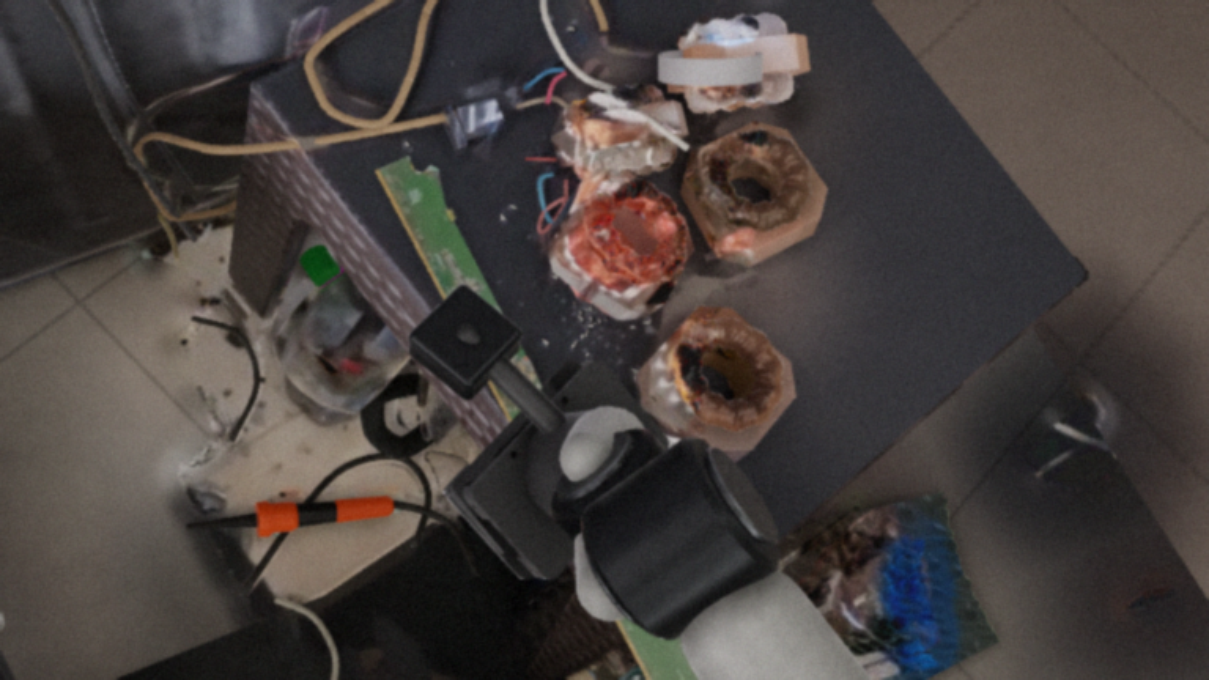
Prompt: Grasp planning: width of the copper coil at (608,251)? Use centimetres.
Response: 9.4 cm

Prompt: Looking at this photo, what's the depth of the copper coil at (608,251)? Use centimetres.
Response: 91.1 cm

Prompt: How far apart are the tan cable at (491,118) and the long green circuit board at (430,227) in real space, point to point? Use centimetres.
Response: 9.2 cm

